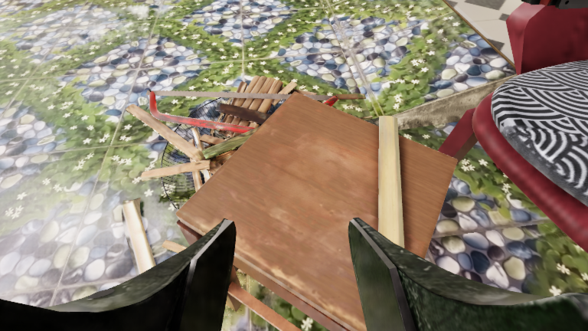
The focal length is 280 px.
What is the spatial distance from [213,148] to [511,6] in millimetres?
1200

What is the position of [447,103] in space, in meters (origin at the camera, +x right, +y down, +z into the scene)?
(0.451, -0.183, 0.831)

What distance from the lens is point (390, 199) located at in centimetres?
27.4

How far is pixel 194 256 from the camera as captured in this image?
96 mm

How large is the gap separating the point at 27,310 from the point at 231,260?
104mm

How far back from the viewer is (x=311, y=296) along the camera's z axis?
22.8cm

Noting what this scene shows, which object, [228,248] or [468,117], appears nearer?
[228,248]

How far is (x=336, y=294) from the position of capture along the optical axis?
228mm

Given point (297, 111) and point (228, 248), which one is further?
point (297, 111)

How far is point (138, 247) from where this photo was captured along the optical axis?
2.078ft

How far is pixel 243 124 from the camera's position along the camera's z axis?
0.813m

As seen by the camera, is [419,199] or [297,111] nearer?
[419,199]

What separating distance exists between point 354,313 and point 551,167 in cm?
30.7

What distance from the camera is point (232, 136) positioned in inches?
31.24

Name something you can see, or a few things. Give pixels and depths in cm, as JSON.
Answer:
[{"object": "light brown slat", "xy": [173, 171], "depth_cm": 69.4}, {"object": "long brown strip", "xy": [186, 145], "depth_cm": 74.5}, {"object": "red bow saw", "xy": [208, 125], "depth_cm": 79.1}, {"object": "long pale stick", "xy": [147, 258], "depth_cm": 62.0}, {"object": "small brown slatted panel", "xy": [276, 84], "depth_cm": 88.1}, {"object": "pale yellow strip", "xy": [388, 143], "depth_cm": 31.9}]

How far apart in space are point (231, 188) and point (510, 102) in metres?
0.403

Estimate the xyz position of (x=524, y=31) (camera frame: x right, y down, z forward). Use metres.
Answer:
(0.351, -0.205, 0.431)

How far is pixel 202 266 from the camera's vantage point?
95mm
